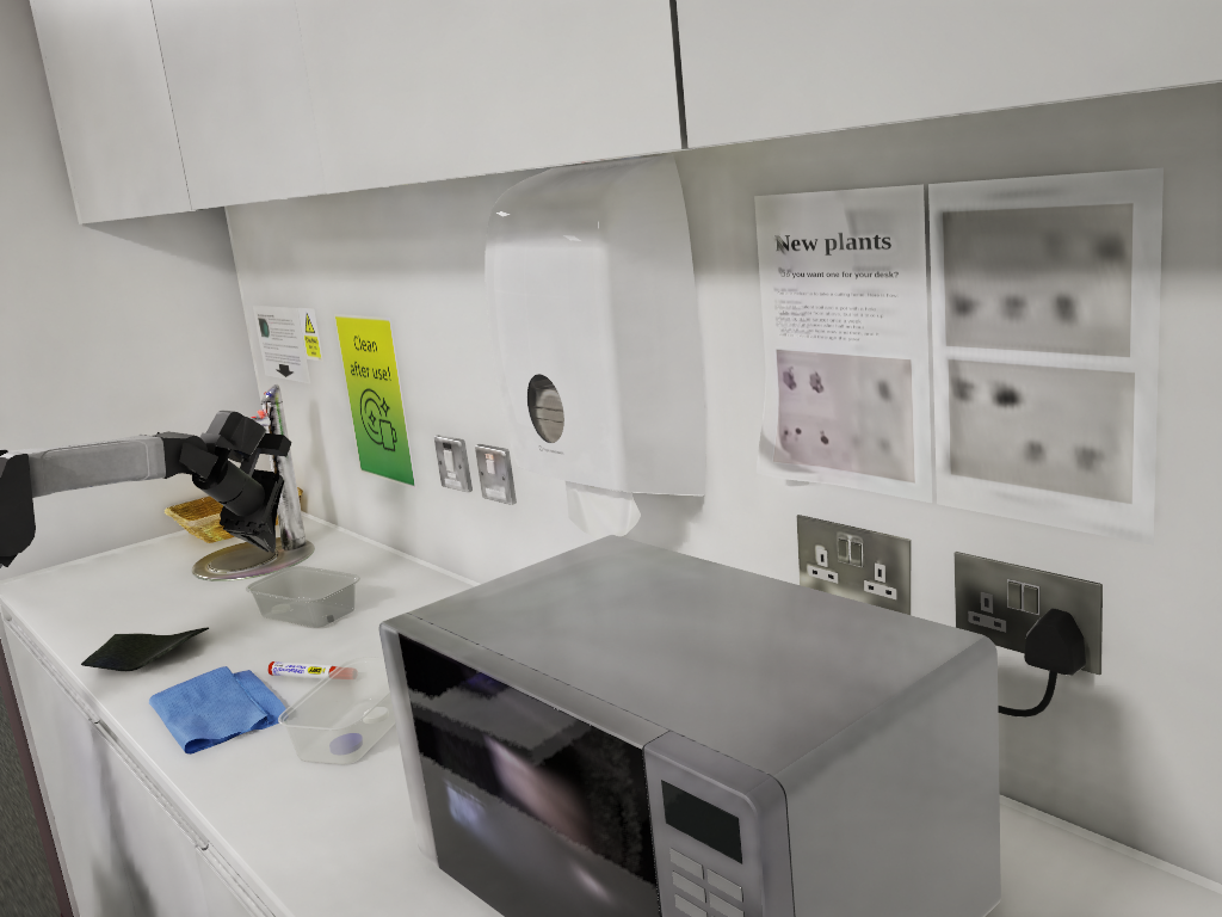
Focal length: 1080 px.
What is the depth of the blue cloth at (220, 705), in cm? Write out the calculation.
Real size ~ 13.4 cm
Endpoints: (166, 726), (268, 688)
Apparent size = sqrt((268 - 166)**2 + (726 - 688)**2) = 109 px
Distance from the camera = focal length * real size / apparent size = 1080 * 13.4 / 109 = 132.8 cm
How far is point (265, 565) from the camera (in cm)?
198.3
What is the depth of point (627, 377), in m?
1.182
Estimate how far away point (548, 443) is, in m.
1.279
